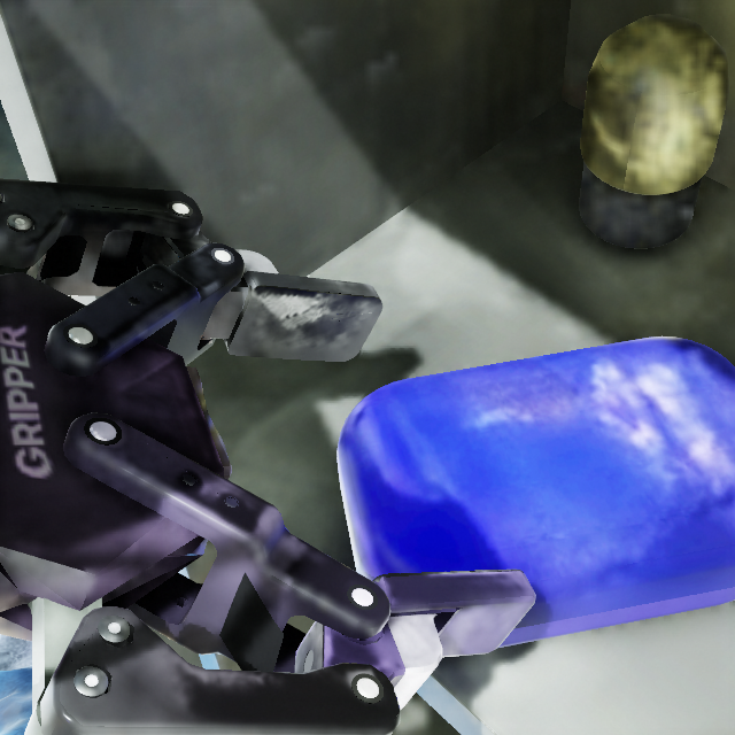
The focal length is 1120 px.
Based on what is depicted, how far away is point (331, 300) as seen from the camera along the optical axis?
28.3 centimetres

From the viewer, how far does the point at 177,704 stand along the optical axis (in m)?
0.174

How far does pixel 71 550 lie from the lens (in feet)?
0.631

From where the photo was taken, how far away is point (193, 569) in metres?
0.418

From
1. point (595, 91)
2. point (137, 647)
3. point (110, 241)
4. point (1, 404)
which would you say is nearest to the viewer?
point (137, 647)

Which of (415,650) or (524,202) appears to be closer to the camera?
(415,650)

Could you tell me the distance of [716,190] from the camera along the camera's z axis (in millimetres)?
385

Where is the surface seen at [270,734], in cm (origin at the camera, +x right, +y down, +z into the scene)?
(-1.5, 5.8, 17.9)

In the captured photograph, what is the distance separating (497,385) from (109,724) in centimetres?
15.1

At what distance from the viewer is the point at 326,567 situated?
0.685 feet

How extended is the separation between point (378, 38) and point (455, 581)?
176 millimetres

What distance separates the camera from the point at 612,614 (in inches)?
10.74

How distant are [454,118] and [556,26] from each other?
2.08 inches

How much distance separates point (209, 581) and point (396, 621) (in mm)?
36

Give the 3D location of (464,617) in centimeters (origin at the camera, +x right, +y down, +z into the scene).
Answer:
(2.0, 5.1, 22.7)

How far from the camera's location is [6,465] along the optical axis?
0.653ft

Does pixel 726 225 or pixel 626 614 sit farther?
pixel 726 225
